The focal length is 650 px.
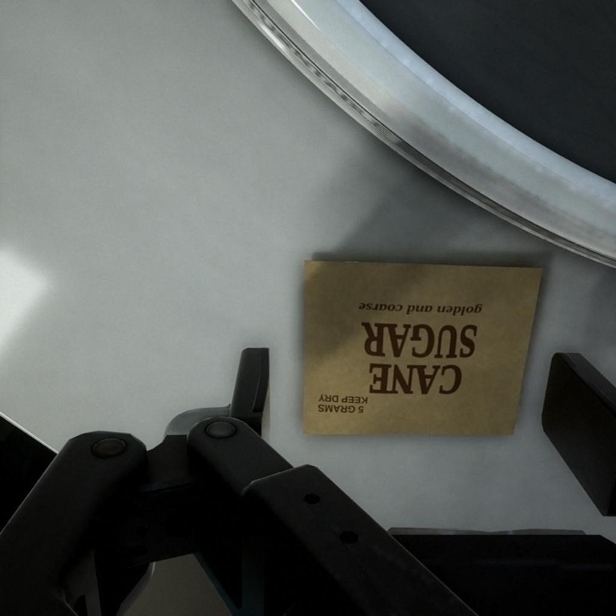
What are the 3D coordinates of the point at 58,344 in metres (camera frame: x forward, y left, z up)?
(0.178, 0.069, -0.010)

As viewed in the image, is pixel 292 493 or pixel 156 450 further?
pixel 156 450

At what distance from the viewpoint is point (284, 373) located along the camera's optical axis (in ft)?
0.595

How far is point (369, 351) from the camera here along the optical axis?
6.79 inches

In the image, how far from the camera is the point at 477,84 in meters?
0.134

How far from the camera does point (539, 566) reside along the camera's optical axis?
0.088 meters

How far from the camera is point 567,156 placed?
0.139 metres

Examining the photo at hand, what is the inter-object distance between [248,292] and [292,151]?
39 mm

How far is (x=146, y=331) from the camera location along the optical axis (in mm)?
177

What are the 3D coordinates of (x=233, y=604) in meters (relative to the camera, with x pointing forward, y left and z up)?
(0.107, 0.012, -0.049)

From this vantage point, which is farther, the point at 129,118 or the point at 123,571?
the point at 129,118

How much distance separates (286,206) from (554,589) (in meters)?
0.109

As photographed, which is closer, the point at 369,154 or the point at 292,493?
the point at 292,493

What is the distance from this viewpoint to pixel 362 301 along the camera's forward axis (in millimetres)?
169

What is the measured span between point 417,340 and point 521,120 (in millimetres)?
61

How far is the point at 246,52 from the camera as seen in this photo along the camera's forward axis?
0.152m

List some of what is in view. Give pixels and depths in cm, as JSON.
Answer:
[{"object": "brown sachet", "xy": [357, 354], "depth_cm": 17.3}]

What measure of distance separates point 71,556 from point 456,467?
0.132m
